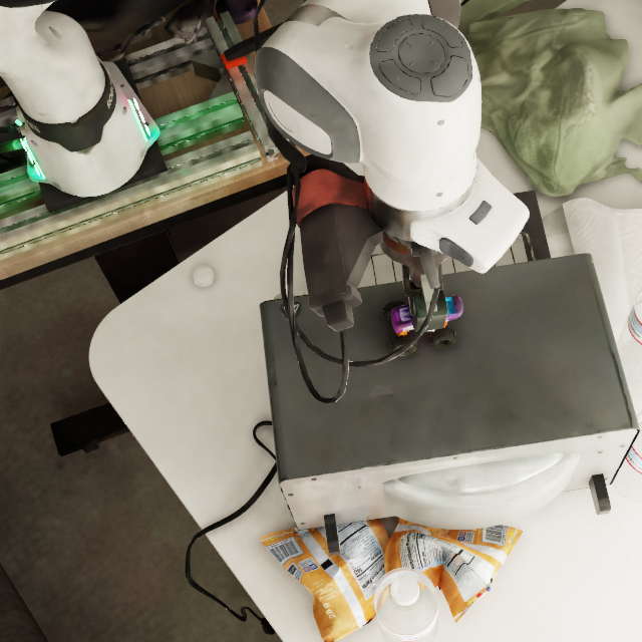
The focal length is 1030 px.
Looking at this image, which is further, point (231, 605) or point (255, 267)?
point (231, 605)

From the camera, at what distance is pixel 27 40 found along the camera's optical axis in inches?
43.80

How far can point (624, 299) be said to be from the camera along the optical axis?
126.6 centimetres

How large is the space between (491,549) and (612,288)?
0.37 m

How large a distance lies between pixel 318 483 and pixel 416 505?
11.2cm

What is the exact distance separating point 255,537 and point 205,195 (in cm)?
48.6

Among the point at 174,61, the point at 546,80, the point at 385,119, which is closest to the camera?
the point at 385,119

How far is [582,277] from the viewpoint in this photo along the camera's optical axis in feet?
3.52

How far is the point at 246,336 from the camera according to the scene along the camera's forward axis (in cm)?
130.7

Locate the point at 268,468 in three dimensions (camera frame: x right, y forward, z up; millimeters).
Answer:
(-63, 1225, -176)

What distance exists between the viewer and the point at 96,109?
1257 mm

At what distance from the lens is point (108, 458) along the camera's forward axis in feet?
6.72

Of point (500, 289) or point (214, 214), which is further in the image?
point (214, 214)

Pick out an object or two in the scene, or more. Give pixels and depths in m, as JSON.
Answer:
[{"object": "black power cord", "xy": [238, 513], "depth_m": 1.180}]

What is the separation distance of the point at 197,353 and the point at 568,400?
1.628 ft

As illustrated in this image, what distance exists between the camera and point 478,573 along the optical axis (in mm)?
1091

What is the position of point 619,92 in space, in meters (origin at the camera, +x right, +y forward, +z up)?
(0.408, 1.407, 0.312)

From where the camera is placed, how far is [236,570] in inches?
46.23
